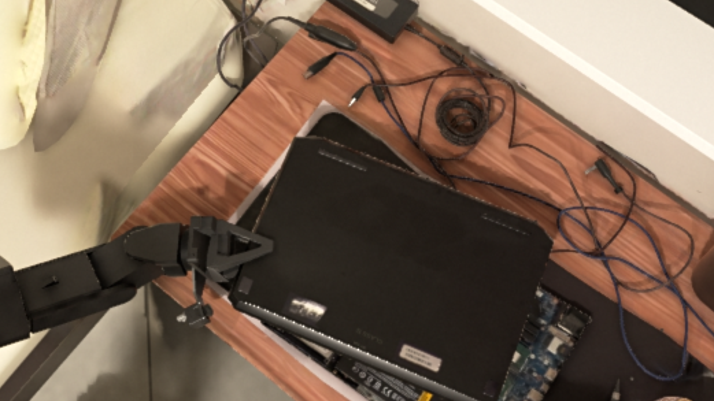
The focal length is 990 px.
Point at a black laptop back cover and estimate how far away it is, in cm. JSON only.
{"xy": [424, 322], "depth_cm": 126.7}
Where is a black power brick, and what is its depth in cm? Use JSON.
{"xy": [358, 3], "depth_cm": 150.3}
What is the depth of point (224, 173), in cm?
145.1
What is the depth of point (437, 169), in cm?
142.3
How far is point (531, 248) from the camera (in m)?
1.29
